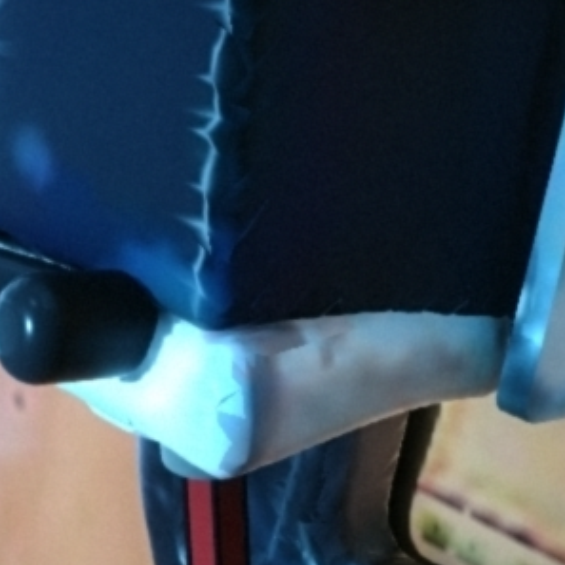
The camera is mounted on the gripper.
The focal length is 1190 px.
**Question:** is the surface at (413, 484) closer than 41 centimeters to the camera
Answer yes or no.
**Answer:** Yes

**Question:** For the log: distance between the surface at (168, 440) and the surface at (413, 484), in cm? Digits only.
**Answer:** 10.0

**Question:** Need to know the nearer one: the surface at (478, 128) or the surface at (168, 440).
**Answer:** surface at (168, 440)

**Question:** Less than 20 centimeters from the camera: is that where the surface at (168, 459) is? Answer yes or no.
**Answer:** Yes

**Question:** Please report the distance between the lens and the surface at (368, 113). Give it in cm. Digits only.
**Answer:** 11.2

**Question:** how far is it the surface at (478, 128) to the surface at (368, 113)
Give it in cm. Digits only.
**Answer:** 1.8

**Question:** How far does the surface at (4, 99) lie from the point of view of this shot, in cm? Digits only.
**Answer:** 12.2

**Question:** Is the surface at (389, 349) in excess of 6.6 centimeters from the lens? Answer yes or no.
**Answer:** Yes

